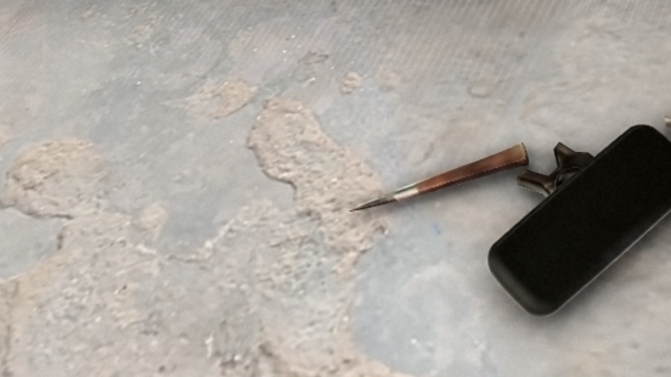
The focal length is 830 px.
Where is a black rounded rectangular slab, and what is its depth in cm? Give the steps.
Position in the image: (661, 176)
Endpoints: (561, 184), (622, 255)
Size in the image = √((622 − 561)² + (255 − 184)²) = 94 px
True size ≈ 4.6 cm
Depth = focal length × true size ÷ size in the image = 830 × 4.6 ÷ 94 = 40.6 cm
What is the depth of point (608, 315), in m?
0.399
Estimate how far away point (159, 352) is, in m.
0.458
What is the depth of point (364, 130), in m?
0.516
